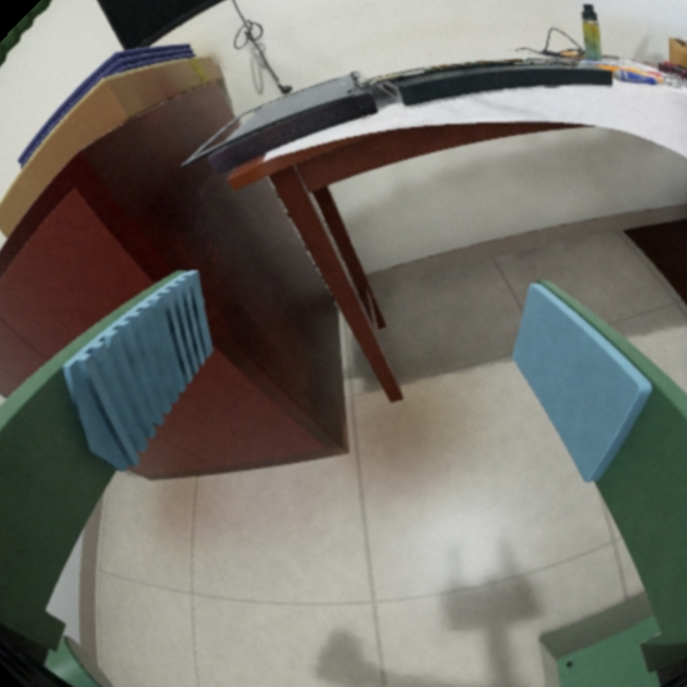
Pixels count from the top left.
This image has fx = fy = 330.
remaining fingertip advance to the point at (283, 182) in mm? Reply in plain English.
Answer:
415 millimeters along the approach axis.
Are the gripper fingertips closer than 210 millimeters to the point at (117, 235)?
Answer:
no
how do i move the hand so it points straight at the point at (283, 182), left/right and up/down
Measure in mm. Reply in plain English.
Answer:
The move is 123 millimeters left and 28 millimeters up.
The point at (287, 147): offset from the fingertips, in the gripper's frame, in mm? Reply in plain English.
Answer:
In the end effector's frame, the offset from the fingertips to the point at (287, 147) is 104 millimeters left, 77 millimeters up and 370 millimeters forward.
